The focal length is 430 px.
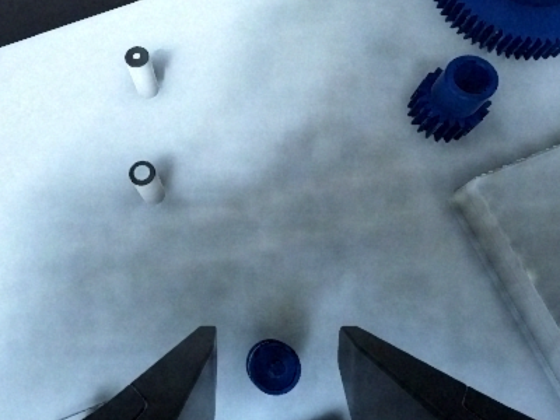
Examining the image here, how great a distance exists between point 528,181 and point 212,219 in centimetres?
9.4

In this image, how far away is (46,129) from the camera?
0.142 meters

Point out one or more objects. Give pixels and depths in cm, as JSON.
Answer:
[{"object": "blue stepped cylinder", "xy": [276, 367], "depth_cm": 10.6}]

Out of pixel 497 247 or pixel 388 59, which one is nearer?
pixel 497 247

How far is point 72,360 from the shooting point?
0.121 m

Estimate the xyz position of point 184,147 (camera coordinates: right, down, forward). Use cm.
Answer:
(-3.4, -2.1, 14.5)

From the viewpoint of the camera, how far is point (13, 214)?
0.132m

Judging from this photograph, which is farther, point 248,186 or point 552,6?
point 552,6

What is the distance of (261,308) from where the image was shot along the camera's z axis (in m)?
0.132

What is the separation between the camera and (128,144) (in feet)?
0.469

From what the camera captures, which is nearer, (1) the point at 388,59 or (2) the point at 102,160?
(2) the point at 102,160

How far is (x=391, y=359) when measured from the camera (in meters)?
0.085

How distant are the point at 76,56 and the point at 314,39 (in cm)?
8.7

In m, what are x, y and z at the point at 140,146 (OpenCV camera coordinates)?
(-0.048, -0.022, 0.143)

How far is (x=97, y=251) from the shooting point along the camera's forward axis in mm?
131

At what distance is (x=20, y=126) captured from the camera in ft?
0.463

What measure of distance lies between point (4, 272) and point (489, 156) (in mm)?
162
